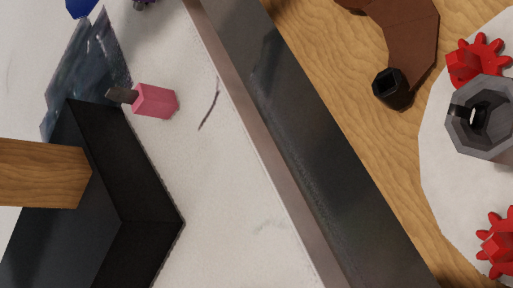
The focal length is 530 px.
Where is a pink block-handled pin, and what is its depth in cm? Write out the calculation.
Position in the image: (163, 102)
Edges: (106, 92), (178, 106)
Apparent size = √((178 − 106)² + (106 − 92)²) = 73 px
Actual size ≈ 4.5 cm
Depth = focal length × actual size ÷ apparent size = 530 × 4.5 ÷ 73 = 32.7 cm
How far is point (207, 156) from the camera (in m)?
0.312
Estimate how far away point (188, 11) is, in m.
0.350
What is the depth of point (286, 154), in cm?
138.3
